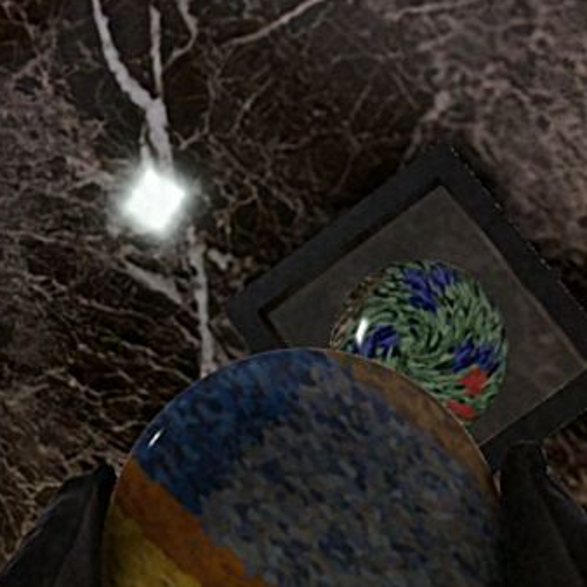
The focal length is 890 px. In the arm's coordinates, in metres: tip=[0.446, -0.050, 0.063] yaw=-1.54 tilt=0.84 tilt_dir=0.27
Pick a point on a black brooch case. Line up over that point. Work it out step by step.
Black brooch case: at (441, 211)
Where the gripper would land: (421, 446)
Error right in the picture ~ 0.008 m
Error up in the picture ~ 0.057 m
Picture right, in the arm's axes = (cos(yaw), sin(yaw)) = (cos(-1.54), sin(-1.54)) = (0.031, -1.000)
Picture up, in the arm's axes = (-sin(yaw), cos(yaw)) = (1.000, 0.031)
Move = error right * picture right + error up * picture up = 0.008 * (0.031, -1.000) + 0.057 * (1.000, 0.031) = (0.057, -0.006) m
Goal = tip + move = (0.446, -0.050) + (0.057, -0.006) = (0.503, -0.056) m
Length of the move = sqrt(0.057**2 + (-0.006)**2) = 0.057 m
Lined up to begin with (within 0.02 m)? 0.057 >= 0.02, so no
